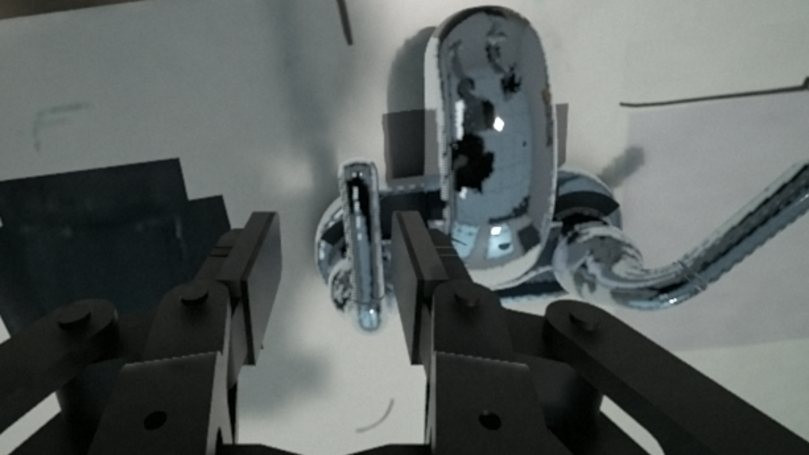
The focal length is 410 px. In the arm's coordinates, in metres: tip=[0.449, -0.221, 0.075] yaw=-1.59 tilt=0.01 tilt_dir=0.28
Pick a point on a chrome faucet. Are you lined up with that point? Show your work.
Chrome faucet: pixel (506, 157)
Where the gripper would land: (339, 165)
Offset right in the image ≈ 0.053 m
Offset up in the image ≈ 0.021 m
Image right, in the arm's axes = (cos(yaw), sin(yaw)) = (cos(-1.59), sin(-1.59)) = (-0.019, -1.000)
Image up, in the arm's axes = (-sin(yaw), cos(yaw)) = (1.000, -0.019)
Move = offset right × image right + offset up × image up = 0.053 × (-0.019, -1.000) + 0.021 × (1.000, -0.019) = (0.020, -0.053) m
Goal = tip + move = (0.449, -0.221) + (0.020, -0.053) = (0.469, -0.274) m
Length of the move = √(0.020² + (-0.053)²) = 0.057 m
Lined up (within 0.02 m)? 0.057 ≥ 0.02, so no
